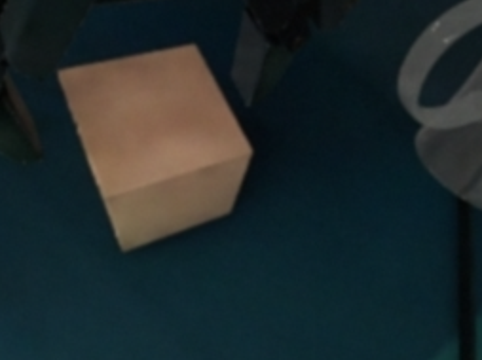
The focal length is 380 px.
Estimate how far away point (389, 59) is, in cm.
27.5
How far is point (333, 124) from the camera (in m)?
0.241
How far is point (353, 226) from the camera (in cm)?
21.2
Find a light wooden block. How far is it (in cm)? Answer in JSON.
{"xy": [135, 114], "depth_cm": 14.6}
